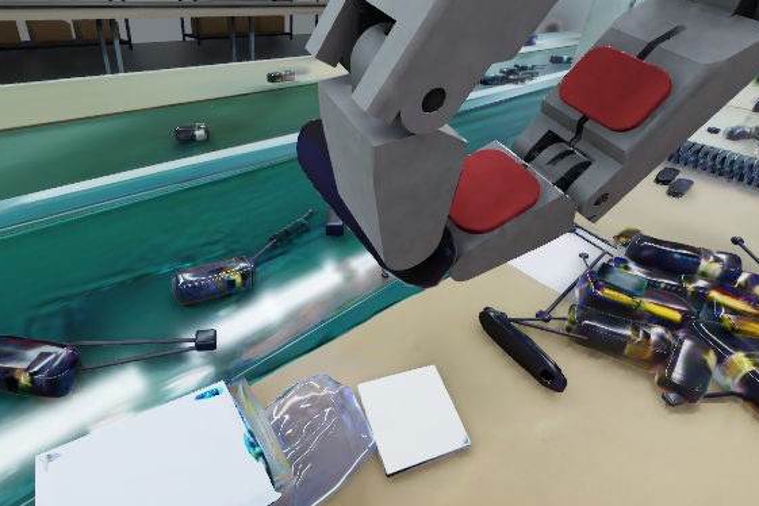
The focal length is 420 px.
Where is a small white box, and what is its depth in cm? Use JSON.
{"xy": [428, 413], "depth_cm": 36.8}
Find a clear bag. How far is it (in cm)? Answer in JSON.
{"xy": [302, 429], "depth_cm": 31.6}
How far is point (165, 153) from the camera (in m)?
0.896
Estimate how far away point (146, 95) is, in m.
1.262
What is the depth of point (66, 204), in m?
0.671
